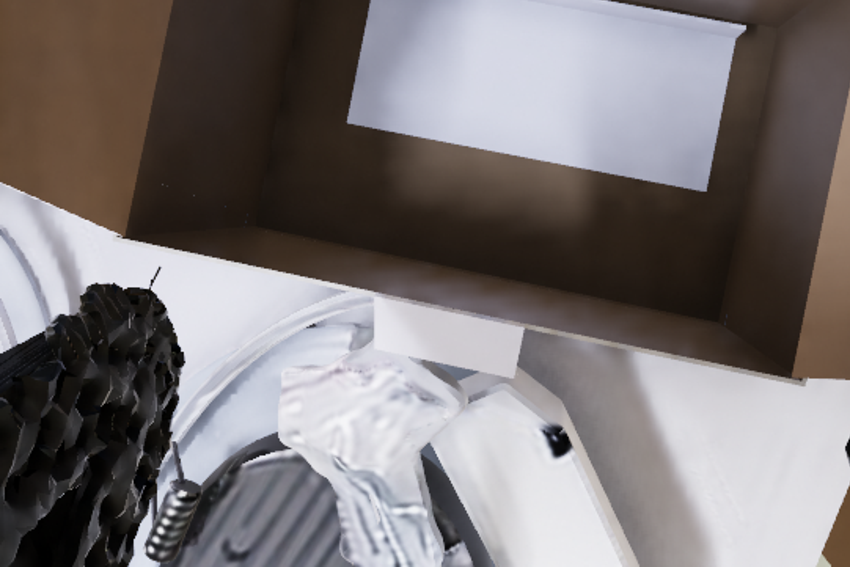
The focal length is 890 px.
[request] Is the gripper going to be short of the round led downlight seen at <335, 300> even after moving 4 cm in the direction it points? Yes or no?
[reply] yes
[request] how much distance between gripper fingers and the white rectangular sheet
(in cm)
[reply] 13.0 cm
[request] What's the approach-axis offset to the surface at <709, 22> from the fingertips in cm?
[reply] 11.9 cm
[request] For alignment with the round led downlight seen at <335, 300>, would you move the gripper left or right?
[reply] left
